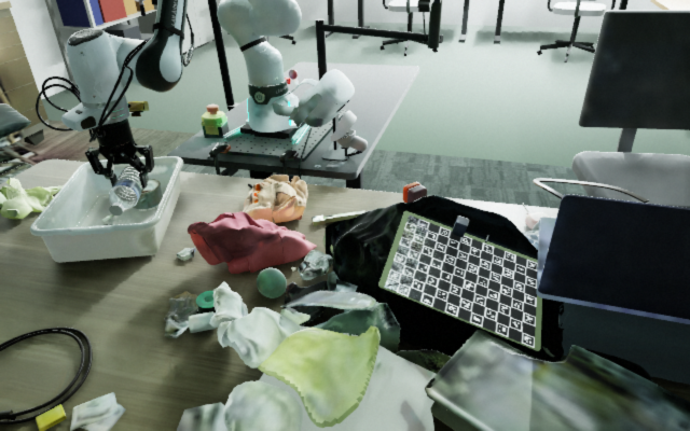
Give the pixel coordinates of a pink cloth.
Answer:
(224, 233)

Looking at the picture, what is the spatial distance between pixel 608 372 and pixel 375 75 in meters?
1.791

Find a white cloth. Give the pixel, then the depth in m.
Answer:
[233,315], 0.837 m

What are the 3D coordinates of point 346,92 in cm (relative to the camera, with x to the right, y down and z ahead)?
(0.5, -35.2, 142.5)

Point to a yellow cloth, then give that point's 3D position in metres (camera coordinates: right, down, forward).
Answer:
(307, 360), at (-0.056, 0.219, 0.757)

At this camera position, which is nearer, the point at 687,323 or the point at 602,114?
the point at 687,323

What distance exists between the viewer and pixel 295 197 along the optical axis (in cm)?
116.9

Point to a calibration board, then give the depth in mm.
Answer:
(509, 283), 848 mm

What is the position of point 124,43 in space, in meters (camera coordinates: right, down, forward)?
(-0.464, -0.362, 1.052)

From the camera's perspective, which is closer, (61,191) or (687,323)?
(687,323)

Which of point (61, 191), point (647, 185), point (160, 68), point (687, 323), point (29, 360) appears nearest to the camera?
point (687, 323)

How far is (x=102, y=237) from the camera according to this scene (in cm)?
107.7

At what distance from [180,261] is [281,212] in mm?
254

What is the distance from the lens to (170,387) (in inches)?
32.01

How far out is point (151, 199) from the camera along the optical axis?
1296 millimetres

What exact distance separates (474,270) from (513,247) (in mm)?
113

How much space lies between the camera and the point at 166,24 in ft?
3.373

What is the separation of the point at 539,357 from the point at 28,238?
3.791 ft

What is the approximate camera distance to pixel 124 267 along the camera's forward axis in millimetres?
1093

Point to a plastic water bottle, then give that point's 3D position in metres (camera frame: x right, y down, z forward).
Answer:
(128, 190), at (-0.483, -0.057, 1.118)

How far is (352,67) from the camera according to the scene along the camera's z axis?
2.404 m

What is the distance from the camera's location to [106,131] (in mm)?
1066

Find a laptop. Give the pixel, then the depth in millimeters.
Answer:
[631,263], 708 millimeters
